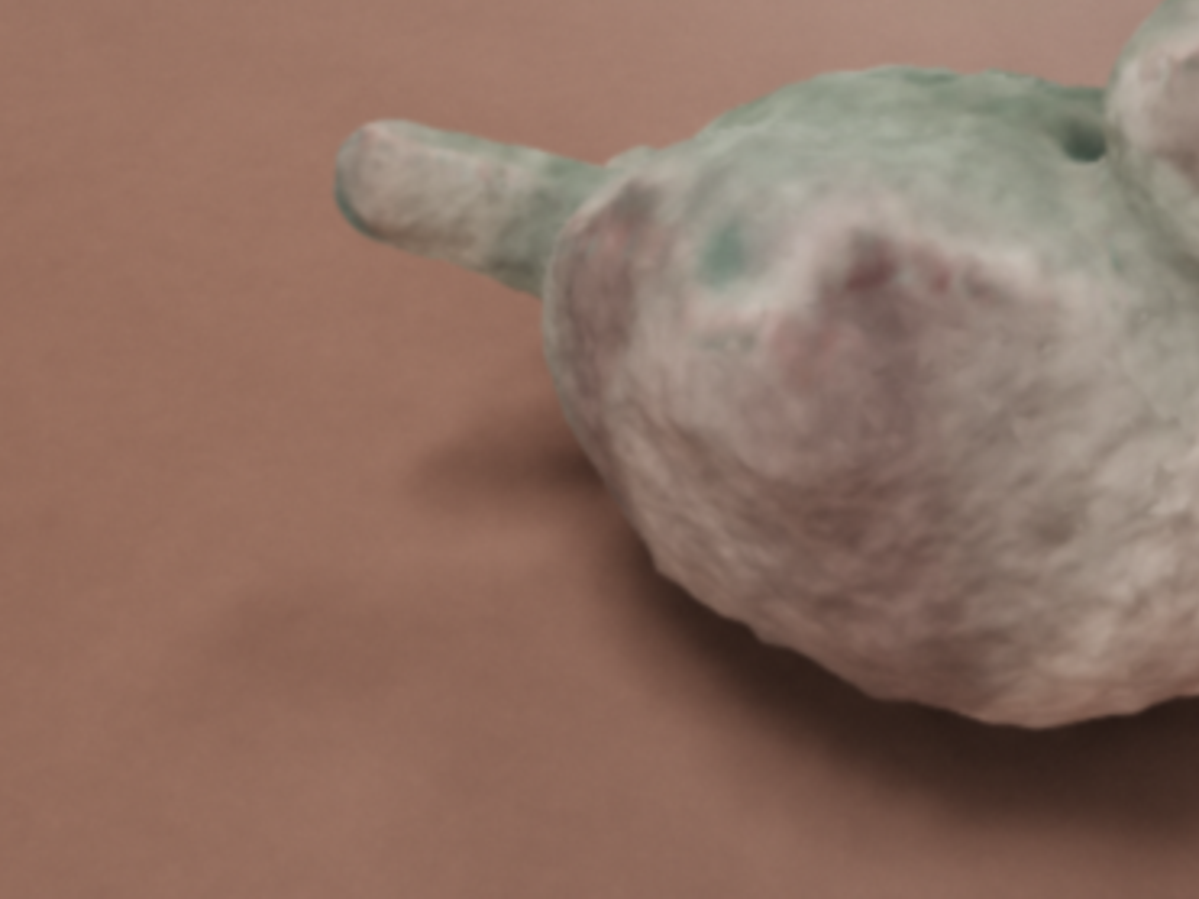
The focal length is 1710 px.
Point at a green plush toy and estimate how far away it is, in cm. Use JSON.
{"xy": [867, 347], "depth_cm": 15.2}
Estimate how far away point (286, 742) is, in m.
0.174
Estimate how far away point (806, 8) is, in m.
0.361
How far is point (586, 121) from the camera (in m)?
0.306
